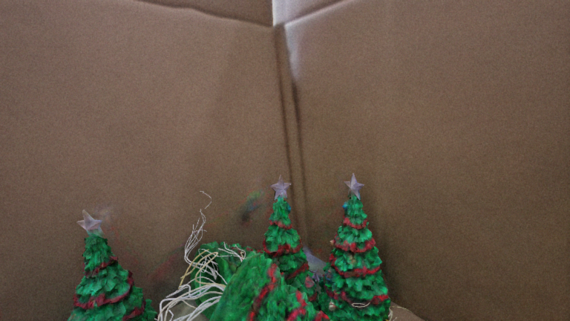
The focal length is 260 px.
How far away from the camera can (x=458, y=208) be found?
307 millimetres

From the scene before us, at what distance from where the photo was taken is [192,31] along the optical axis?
1.308ft

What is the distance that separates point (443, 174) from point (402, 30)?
18.2cm

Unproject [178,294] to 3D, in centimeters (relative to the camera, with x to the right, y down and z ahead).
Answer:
(-16.3, 20.4, 40.1)

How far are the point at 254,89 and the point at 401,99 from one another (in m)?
0.25

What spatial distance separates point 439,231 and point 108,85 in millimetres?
454

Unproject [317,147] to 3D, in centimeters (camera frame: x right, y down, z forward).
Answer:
(5.7, -2.3, 46.4)

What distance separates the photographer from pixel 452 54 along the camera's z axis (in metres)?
0.29

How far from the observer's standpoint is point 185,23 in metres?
0.39

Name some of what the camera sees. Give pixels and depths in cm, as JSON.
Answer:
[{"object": "green tree", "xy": [344, 298], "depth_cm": 34.5}]

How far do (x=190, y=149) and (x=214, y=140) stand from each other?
42 mm

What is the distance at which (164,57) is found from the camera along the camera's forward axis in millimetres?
374

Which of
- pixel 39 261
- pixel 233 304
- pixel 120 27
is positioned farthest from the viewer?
pixel 120 27

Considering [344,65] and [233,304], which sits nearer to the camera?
[233,304]

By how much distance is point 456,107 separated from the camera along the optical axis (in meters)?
0.29

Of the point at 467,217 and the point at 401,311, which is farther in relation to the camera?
the point at 401,311

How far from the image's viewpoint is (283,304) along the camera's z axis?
27.1 centimetres

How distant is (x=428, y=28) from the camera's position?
0.994 ft
